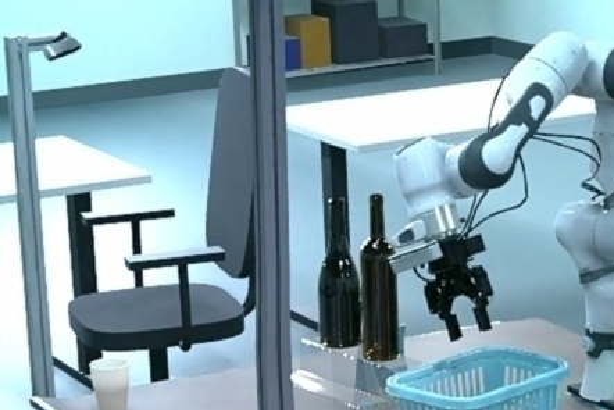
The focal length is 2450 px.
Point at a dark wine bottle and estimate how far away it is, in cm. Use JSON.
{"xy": [347, 317], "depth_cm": 482.0}
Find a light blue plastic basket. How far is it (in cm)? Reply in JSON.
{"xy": [503, 357], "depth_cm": 469.1}
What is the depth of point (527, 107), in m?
4.50
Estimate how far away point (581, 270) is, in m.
4.85
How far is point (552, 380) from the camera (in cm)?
451.6
